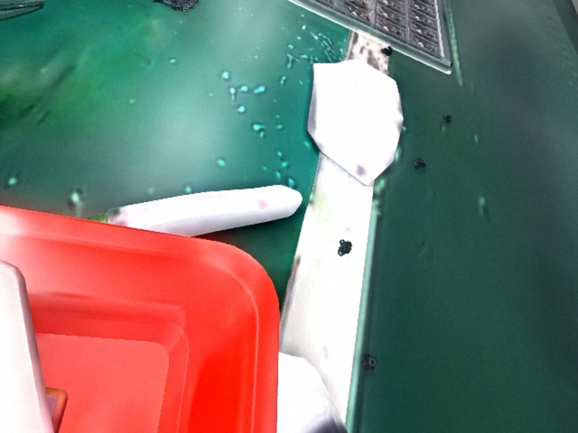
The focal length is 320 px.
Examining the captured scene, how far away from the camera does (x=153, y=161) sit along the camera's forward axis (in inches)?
8.59

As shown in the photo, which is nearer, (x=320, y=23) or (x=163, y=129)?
(x=163, y=129)

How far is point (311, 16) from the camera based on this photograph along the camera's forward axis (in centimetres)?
34.9

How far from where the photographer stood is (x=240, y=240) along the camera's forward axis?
21.6 centimetres

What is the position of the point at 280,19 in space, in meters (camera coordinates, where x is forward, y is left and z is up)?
(0.329, 0.009, 0.202)

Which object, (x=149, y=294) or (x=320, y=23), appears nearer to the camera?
(x=149, y=294)

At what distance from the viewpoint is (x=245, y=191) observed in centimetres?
20.4

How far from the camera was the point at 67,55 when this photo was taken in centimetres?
22.9

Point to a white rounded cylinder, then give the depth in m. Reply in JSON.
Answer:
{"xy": [239, 206], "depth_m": 0.193}

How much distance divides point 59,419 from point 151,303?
1.57 inches

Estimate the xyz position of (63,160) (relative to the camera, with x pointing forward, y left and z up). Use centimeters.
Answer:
(19.8, 13.9, 3.5)

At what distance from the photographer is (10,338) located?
7.9cm

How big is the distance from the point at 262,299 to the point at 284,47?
0.284 metres

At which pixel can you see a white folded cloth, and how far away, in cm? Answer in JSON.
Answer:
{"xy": [354, 142], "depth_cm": 28.1}

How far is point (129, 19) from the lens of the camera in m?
0.262

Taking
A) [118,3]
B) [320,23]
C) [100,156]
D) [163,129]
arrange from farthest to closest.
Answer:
[320,23], [118,3], [163,129], [100,156]

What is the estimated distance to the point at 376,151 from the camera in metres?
0.286

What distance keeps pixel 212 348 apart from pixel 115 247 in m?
0.046

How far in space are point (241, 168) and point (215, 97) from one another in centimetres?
6.7
